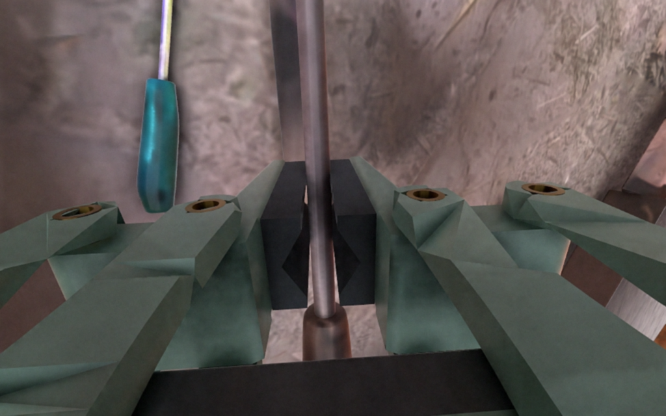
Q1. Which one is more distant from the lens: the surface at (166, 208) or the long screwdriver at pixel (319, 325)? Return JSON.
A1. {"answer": "surface at (166, 208)"}

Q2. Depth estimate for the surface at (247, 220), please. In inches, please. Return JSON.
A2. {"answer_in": 2.0}

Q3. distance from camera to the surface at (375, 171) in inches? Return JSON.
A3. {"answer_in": 3.2}

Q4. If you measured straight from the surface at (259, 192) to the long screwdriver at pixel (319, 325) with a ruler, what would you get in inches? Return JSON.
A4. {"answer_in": 2.1}

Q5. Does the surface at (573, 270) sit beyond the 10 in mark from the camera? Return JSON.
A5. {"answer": true}

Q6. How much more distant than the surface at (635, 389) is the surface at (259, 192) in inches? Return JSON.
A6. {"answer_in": 2.0}

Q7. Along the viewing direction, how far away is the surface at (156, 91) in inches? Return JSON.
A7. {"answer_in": 7.5}

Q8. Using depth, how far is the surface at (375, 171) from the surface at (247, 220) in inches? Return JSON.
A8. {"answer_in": 1.6}

